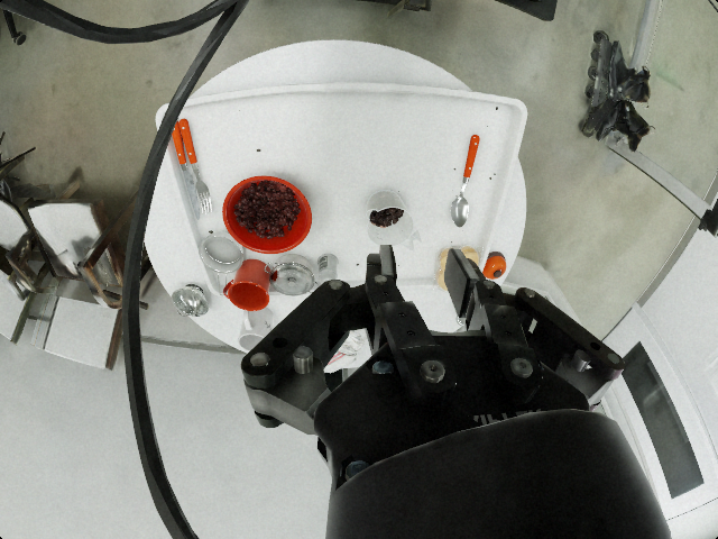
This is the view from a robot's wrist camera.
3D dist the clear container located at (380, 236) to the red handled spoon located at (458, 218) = 17 cm.
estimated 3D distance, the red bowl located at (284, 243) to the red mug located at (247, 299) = 18 cm.
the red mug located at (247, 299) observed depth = 65 cm.
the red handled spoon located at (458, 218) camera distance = 60 cm.
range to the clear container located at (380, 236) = 57 cm.
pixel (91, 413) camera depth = 80 cm.
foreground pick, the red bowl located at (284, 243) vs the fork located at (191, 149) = The fork.
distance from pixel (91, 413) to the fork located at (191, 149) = 114 cm.
